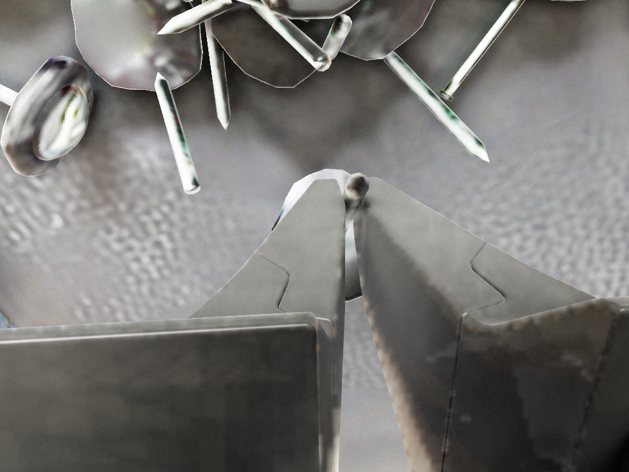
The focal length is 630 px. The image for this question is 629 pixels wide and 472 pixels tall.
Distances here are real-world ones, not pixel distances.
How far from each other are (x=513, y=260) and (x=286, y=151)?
0.098m

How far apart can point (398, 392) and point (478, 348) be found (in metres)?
0.032

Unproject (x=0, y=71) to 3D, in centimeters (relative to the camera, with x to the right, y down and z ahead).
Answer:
(-7.3, -3.8, 14.7)

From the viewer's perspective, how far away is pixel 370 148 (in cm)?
16.3

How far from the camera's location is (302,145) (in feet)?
0.530

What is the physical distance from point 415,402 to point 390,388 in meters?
0.012

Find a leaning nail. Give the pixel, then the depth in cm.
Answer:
(60, 93), 13.3 cm

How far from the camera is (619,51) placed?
0.154 meters

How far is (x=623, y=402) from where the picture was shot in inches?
1.60

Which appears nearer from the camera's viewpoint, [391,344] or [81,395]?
[81,395]

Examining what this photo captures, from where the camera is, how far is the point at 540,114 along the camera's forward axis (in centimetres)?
16.1

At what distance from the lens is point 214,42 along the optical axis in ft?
0.443

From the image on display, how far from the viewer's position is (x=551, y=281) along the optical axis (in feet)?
0.219

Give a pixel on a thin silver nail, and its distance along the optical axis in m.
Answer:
(461, 74), 0.150 m

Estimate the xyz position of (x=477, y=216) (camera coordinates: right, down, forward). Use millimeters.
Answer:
(46, -6, 176)

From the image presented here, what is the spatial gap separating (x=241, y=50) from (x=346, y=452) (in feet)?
0.492

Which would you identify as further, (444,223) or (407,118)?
(407,118)

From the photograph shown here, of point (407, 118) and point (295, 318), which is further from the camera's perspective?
point (407, 118)

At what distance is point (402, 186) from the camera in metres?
0.170
